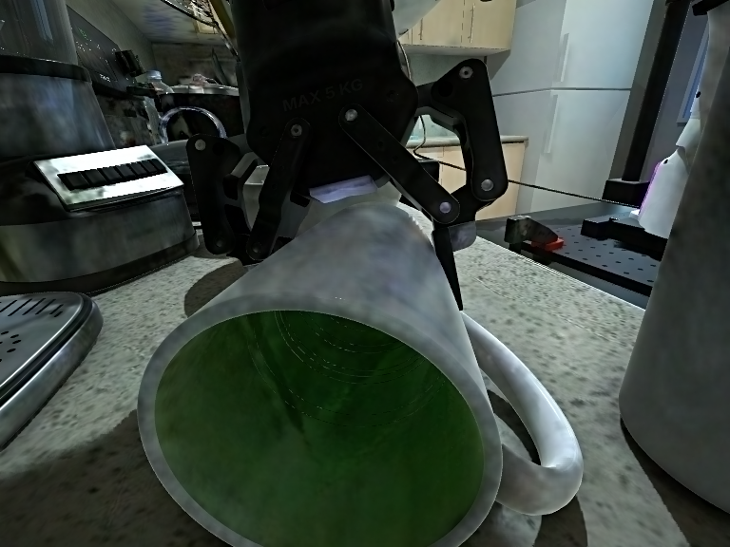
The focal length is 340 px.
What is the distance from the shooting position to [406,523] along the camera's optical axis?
3.77 inches

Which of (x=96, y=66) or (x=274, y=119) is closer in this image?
(x=274, y=119)

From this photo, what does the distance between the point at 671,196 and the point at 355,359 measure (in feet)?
1.549

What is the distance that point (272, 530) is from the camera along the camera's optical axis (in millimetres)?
99

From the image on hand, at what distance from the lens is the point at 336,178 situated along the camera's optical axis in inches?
6.17

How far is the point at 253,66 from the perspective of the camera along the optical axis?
0.477 feet

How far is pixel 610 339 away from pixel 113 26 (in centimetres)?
186.5

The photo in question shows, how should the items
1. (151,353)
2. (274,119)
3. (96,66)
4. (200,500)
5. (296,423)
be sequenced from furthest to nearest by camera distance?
(96,66)
(151,353)
(274,119)
(296,423)
(200,500)

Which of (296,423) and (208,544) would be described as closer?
(208,544)

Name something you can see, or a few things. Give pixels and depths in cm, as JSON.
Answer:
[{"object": "white mug", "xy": [400, 420], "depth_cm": 13.2}]

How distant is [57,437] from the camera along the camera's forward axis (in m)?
0.143

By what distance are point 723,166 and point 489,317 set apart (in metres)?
0.141

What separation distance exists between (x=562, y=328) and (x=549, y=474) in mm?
136

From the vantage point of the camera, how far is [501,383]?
0.150m

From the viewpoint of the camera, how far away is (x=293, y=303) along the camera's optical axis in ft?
0.209

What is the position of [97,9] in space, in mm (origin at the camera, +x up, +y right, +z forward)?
(899, -908, 1165)

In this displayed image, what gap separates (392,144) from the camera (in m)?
0.145

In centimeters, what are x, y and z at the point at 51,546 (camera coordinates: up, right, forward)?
(-8.4, -9.6, 10.6)
